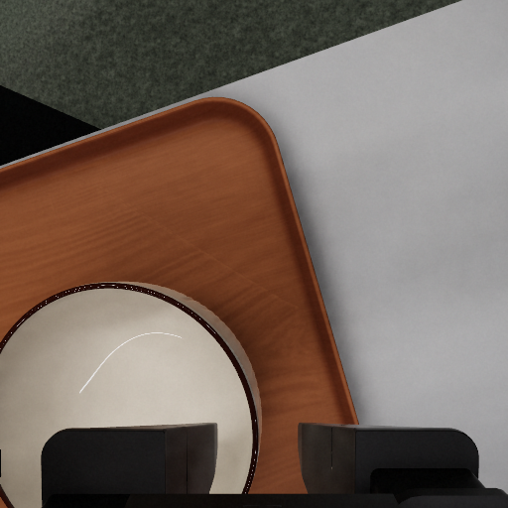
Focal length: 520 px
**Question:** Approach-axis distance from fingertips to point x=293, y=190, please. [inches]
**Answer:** Still 3 in.

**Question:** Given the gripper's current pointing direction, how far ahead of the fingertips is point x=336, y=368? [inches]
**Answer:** Around 2 in to go.

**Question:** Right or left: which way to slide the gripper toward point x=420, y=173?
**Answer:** Right, no doubt.

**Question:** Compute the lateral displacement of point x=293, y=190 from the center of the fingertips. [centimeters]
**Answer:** About 2 cm to the right, I think.

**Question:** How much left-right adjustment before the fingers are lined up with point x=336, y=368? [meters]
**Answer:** My estimate is 0.04 m to the right.

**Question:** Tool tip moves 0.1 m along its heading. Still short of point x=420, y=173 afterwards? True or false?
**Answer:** False.

